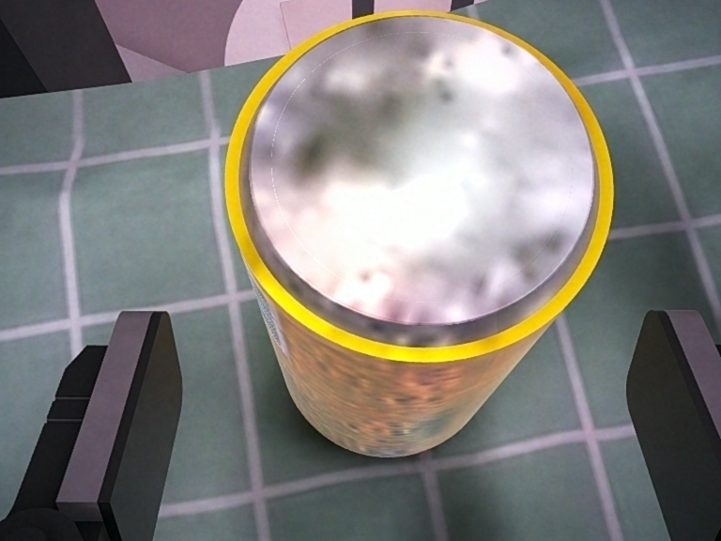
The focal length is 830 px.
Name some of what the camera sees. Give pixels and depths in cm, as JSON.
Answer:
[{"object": "yellow can", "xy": [467, 193], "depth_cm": 10.3}]

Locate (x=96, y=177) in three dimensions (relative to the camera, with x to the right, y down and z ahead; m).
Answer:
(-0.069, -0.024, 0.218)

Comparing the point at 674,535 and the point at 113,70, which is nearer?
the point at 674,535

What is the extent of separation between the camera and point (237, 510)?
0.186 meters

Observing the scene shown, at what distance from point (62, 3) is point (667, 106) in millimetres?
365

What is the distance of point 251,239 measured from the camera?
10.5 centimetres

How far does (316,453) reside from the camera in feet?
0.623

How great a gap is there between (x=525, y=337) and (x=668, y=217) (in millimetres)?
125

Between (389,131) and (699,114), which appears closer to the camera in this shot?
(389,131)

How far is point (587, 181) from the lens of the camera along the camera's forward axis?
0.342ft

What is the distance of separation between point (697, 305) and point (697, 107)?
57 mm

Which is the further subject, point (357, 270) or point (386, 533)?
point (386, 533)

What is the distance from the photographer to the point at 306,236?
0.101 metres

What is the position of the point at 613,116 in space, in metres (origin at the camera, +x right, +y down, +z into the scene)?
(0.068, -0.041, 0.223)

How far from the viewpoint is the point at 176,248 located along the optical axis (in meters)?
0.209

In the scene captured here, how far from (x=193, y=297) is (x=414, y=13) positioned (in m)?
0.108

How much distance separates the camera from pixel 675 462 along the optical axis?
0.121 metres

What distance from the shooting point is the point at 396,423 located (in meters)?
0.142
